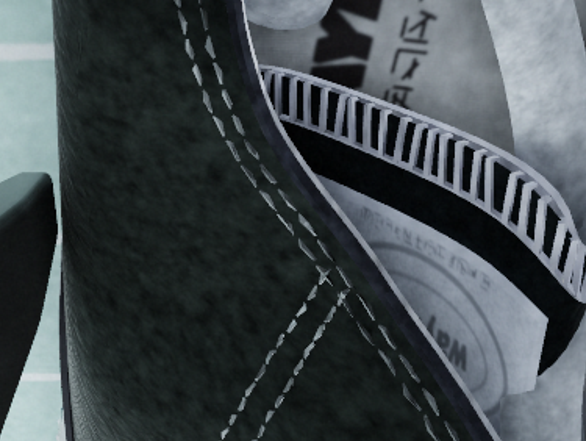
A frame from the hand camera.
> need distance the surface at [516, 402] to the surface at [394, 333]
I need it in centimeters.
2.0
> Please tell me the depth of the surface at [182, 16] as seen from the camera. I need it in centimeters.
6.6
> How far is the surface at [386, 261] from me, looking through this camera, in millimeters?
93
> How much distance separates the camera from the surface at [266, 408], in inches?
3.6
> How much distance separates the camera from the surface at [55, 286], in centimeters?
15.8
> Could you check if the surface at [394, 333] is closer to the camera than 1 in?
No
